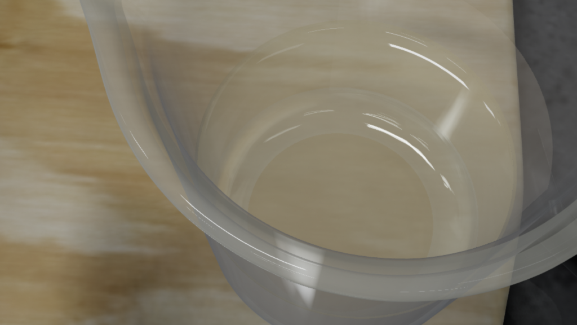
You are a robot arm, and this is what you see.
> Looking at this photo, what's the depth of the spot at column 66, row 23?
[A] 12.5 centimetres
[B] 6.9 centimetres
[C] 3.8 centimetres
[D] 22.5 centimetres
A
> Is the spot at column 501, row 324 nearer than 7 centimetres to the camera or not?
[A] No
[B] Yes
A
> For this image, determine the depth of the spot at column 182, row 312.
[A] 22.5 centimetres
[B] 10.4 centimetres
B
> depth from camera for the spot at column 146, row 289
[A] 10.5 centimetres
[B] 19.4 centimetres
A
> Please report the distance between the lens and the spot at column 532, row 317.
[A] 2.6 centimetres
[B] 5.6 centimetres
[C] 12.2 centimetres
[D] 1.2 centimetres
C
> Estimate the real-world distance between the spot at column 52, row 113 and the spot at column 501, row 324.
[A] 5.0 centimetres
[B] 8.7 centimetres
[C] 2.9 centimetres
B
